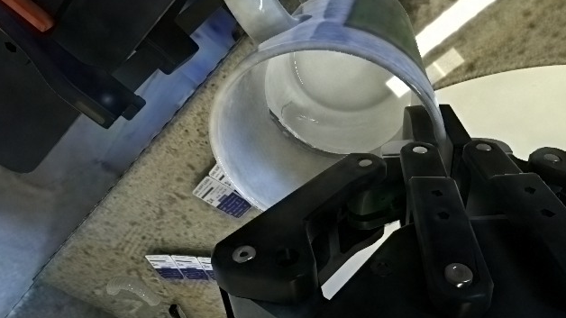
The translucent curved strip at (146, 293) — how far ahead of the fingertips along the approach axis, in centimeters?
17.4 centimeters
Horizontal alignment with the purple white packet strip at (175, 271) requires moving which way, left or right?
left
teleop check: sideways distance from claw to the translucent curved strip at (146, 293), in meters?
left 0.267 meters
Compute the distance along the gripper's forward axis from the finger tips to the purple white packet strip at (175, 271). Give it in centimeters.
15.6 centimeters
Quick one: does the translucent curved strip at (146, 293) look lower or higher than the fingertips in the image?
lower
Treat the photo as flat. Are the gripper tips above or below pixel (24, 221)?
above
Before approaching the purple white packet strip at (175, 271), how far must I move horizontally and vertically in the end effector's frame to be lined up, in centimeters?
left 21.5 centimeters and down 24.5 centimeters
